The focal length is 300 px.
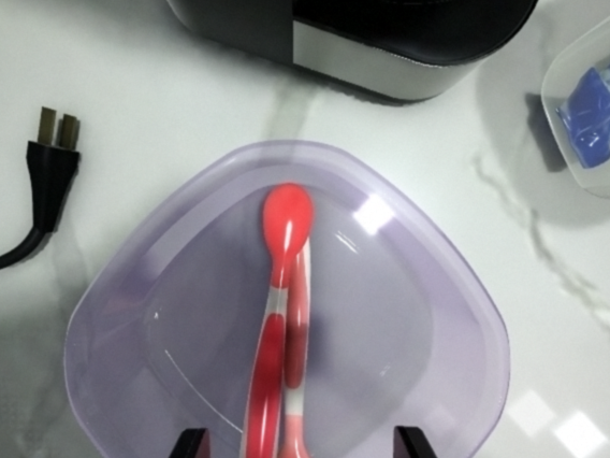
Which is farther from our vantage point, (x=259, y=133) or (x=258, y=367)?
(x=259, y=133)

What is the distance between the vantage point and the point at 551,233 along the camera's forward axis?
17.2 cm

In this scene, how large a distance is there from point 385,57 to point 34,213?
0.592 feet

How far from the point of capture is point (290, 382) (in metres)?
0.14

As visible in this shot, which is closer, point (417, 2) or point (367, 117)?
point (417, 2)

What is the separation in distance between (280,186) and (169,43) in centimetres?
9.8

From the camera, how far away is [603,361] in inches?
6.96

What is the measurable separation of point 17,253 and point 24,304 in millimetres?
38

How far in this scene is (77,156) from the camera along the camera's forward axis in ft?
0.51

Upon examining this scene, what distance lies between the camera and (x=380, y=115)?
0.17 meters

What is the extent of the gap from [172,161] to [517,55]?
7.61 inches

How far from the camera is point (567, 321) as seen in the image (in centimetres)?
17.5

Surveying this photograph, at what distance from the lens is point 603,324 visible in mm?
176

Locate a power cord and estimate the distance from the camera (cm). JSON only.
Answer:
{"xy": [48, 173], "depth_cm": 14.3}

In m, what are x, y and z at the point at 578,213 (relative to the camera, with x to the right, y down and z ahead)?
(0.151, -0.008, 0.172)

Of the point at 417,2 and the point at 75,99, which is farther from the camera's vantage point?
the point at 75,99

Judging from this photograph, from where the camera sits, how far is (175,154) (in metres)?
0.16

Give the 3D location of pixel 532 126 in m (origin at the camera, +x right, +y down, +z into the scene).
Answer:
(0.123, -0.055, 0.169)
